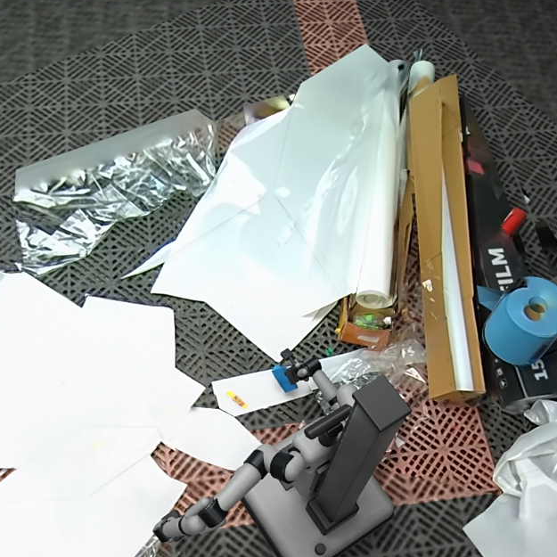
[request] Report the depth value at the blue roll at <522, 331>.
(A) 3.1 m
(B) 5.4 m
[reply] (A)
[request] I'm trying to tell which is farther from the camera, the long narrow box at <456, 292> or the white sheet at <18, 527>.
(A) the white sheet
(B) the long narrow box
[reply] (B)
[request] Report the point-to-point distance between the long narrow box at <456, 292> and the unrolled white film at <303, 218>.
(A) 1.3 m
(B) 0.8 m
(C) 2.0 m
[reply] (B)
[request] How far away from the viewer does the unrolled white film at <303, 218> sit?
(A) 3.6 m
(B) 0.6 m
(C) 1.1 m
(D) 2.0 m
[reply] (A)
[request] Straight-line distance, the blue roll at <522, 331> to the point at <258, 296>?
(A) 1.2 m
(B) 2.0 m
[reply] (A)
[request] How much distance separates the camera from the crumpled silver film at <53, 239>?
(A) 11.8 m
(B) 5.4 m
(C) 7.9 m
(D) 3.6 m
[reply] (D)
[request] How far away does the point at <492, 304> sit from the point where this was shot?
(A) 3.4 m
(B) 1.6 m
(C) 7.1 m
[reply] (A)
